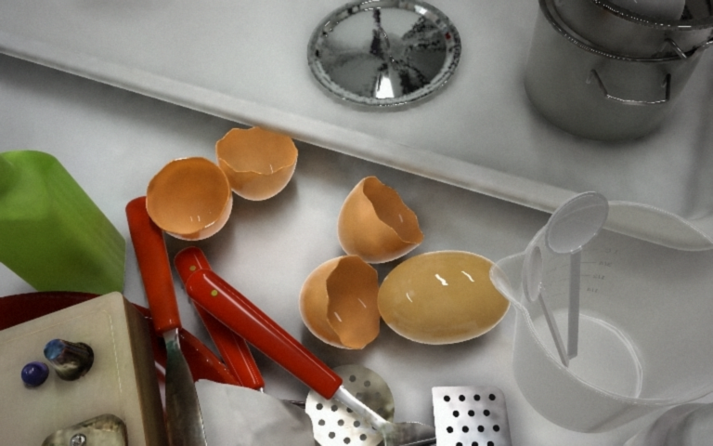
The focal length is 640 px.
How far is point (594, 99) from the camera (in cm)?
34.1
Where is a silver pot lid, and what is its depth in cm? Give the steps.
Position in the image: (368, 32)
Edge pixels: (307, 53), (461, 53)
Size in the image = 461 - 307 = 154 px
True size ≈ 9.9 cm
Depth = focal length * true size / size in the image = 640 * 9.9 / 154 = 41.1 cm
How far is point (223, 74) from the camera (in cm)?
41.5
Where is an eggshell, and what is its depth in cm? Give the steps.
Position in the image: (181, 213)
Edge pixels: (145, 198), (231, 198)
Size in the image = 231 - 145 = 86 px
True size ≈ 4.6 cm
Depth = focal length * true size / size in the image = 640 * 4.6 / 86 = 34.2 cm
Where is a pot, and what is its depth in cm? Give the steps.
Position in the image: (564, 71)
Edge pixels: (526, 58), (676, 101)
Size in the image = sqrt((676 - 526)^2 + (101 - 58)^2) = 156 px
True size ≈ 8.4 cm
Depth = focal length * true size / size in the image = 640 * 8.4 / 156 = 34.5 cm
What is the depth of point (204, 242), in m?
0.36
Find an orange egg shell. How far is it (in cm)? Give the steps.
Position in the image: (362, 224)
Edge pixels: (348, 195), (399, 256)
Size in the image = sqrt((399 - 348)^2 + (256 - 195)^2) = 80 px
True size ≈ 4.0 cm
Depth = focal length * true size / size in the image = 640 * 4.0 / 80 = 32.0 cm
